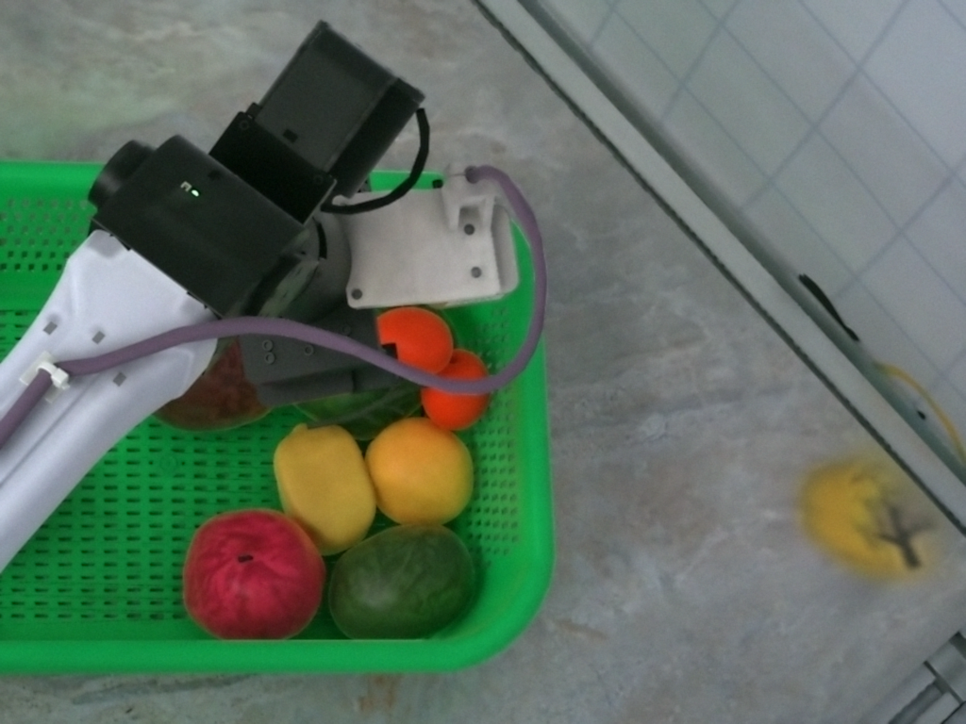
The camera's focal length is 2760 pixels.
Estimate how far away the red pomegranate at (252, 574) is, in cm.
139.9
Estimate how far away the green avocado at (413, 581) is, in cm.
141.8
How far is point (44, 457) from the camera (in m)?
1.029
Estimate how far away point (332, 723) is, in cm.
143.4
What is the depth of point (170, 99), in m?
1.538
